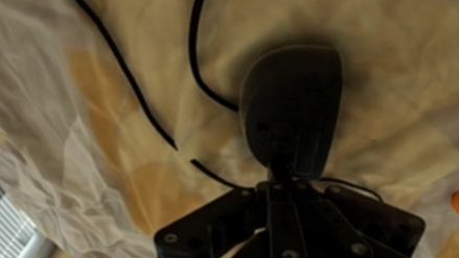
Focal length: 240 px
With respect to the gripper tips, the lateral displacement of the point at (71, 54) is 17.4 centimetres left.
The sideways correction needed to align the end effector with the point at (78, 33) is 15.8 centimetres left.
The approach-axis offset between the TCP and the point at (16, 60) is 6.3 centimetres.
In its own frame, the gripper should go toward the point at (16, 60) by 29.4 centimetres left and 11.8 centimetres up.
Along the camera's viewing axis, the point at (71, 54) is 15.9 centimetres out.
Along the tool axis, the point at (78, 33) sits beyond the tool tip by 2.2 centimetres.
